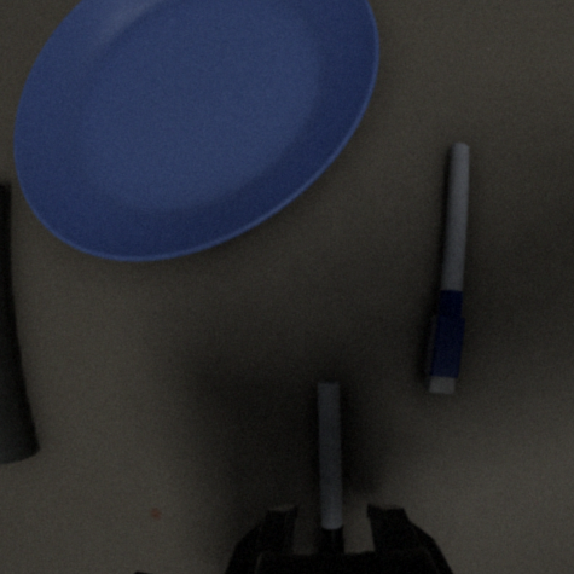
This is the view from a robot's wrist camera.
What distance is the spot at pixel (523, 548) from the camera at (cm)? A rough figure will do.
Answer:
14
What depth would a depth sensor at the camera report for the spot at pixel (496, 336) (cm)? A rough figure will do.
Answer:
15
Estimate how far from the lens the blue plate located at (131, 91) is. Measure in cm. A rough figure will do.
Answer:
18
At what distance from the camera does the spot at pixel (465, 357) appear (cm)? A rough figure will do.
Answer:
15
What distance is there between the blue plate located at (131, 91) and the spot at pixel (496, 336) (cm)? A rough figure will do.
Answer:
21
